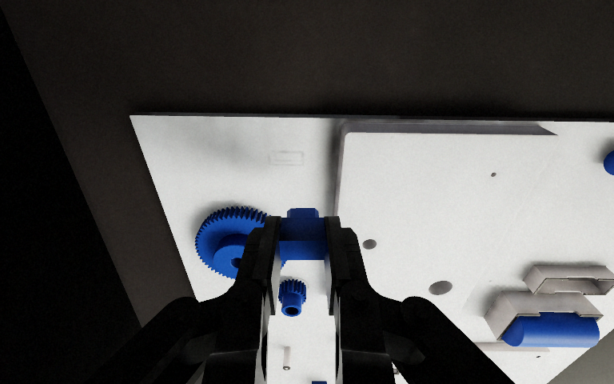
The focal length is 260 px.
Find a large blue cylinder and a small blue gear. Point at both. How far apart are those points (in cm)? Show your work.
Large blue cylinder: at (527, 330), depth ≈ 19.8 cm
Small blue gear: at (297, 298), depth ≈ 20.1 cm
Gap across the image ≈ 17.4 cm
Depth gap = 20.1 - 19.8 = 0.3 cm
Total distance = √(gap across the image² + depth gap²) = √(17.4² + 0.3²) = 17.4 cm
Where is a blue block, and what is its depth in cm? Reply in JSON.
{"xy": [306, 224], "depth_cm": 12.3}
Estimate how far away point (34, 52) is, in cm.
12.8
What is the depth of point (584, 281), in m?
0.208
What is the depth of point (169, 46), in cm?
12.6
